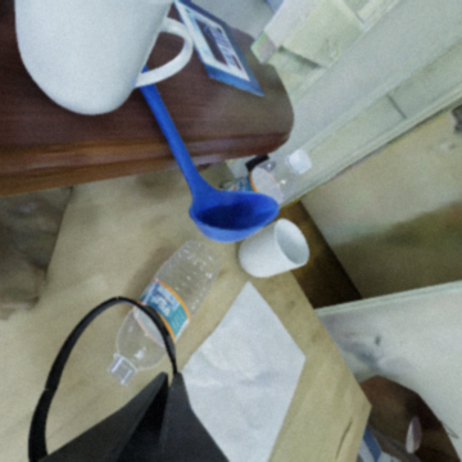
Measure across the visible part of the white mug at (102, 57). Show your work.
True size ≈ 12.2 cm
Opposite edges: (22, 57), (191, 57)
Apparent size = 191 - 22 = 169 px
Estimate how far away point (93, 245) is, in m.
0.320
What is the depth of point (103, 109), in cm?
18.9
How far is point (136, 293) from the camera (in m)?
0.326
